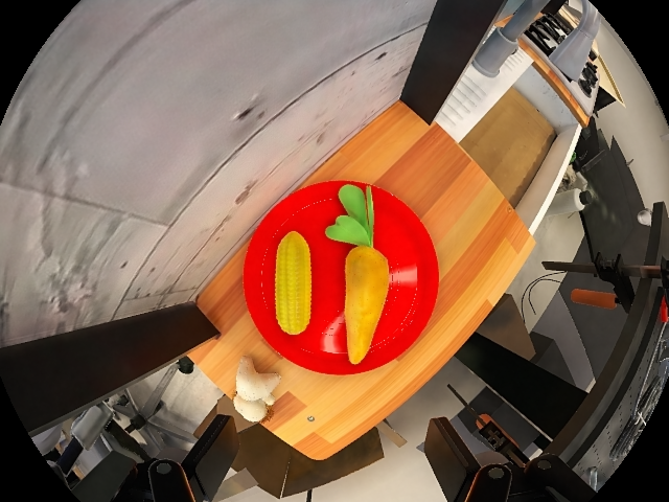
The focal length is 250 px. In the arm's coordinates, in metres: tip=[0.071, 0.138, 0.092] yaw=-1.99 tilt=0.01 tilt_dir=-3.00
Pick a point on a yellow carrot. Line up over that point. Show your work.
Yellow carrot: pixel (373, 275)
Going straight down, the gripper lands at: (332, 336)
Offset right in the picture ~ 0.033 m
Offset up in the picture ~ 0.063 m
Picture right, in the arm's axes = (cos(yaw), sin(yaw)) = (cos(-1.99), sin(-1.99)) = (-0.407, -0.913)
Picture up, in the arm's axes = (-sin(yaw), cos(yaw)) = (0.913, -0.407)
Move = offset right * picture right + offset up * picture up = 0.033 * (-0.407, -0.913) + 0.063 * (0.913, -0.407) = (0.044, -0.056) m
Goal = tip + move = (0.071, 0.138) + (0.044, -0.056) = (0.115, 0.082) m
Distance to move = sqrt(0.044**2 + (-0.056)**2) = 0.071 m
Lined up already (within 0.02 m)? 0.071 >= 0.02, so no
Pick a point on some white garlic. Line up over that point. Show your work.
White garlic: pixel (249, 391)
Going straight down, the gripper lands at: (332, 336)
Offset right in the picture ~ -0.078 m
Offset up in the picture ~ -0.048 m
Picture right, in the arm's axes = (cos(yaw), sin(yaw)) = (cos(-1.99), sin(-1.99)) = (-0.407, -0.913)
Picture up, in the arm's axes = (-sin(yaw), cos(yaw)) = (0.913, -0.407)
Move = offset right * picture right + offset up * picture up = -0.078 * (-0.407, -0.913) + (-0.048) * (0.913, -0.407) = (-0.012, 0.091) m
Goal = tip + move = (0.071, 0.138) + (-0.012, 0.091) = (0.059, 0.229) m
Distance to move = sqrt((-0.012)**2 + 0.091**2) = 0.092 m
Lined up already (within 0.02 m)? 0.092 >= 0.02, so no
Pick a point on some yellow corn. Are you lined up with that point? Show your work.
Yellow corn: pixel (286, 288)
Going straight down, the gripper lands at: (332, 336)
Offset right in the picture ~ -0.038 m
Offset up in the picture ~ 0.052 m
Picture right, in the arm's axes = (cos(yaw), sin(yaw)) = (cos(-1.99), sin(-1.99)) = (-0.407, -0.913)
Picture up, in the arm's axes = (-sin(yaw), cos(yaw)) = (0.913, -0.407)
Move = offset right * picture right + offset up * picture up = -0.038 * (-0.407, -0.913) + 0.052 * (0.913, -0.407) = (0.063, 0.014) m
Goal = tip + move = (0.071, 0.138) + (0.063, 0.014) = (0.134, 0.152) m
Distance to move = sqrt(0.063**2 + 0.014**2) = 0.065 m
Lined up (within 0.02 m)? 0.065 >= 0.02, so no
